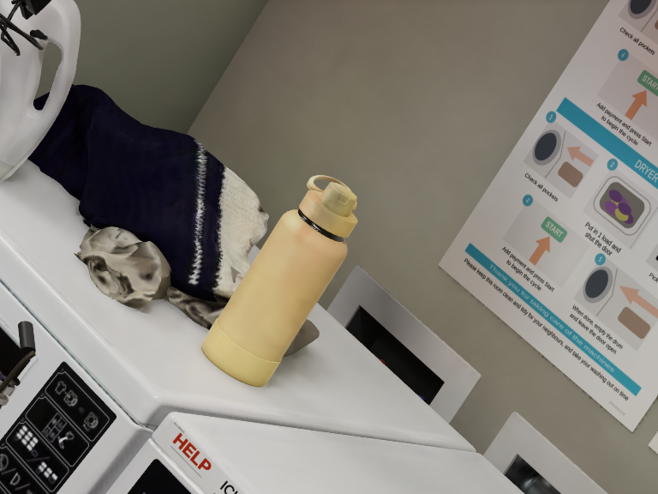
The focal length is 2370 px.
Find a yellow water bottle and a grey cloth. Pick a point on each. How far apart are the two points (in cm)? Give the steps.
Yellow water bottle: pixel (268, 328), depth ~ 281.2 cm
Grey cloth: pixel (141, 265), depth ~ 287.8 cm
Offset across the image ~ 17.0 cm
Depth offset = 287.8 - 281.2 = 6.6 cm
Straight-line distance = sqrt(offset across the image**2 + depth offset**2) = sqrt(17.0**2 + 6.6**2) = 18.2 cm
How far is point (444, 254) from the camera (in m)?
3.358
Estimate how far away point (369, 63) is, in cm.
348.8
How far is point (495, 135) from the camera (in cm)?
333.2
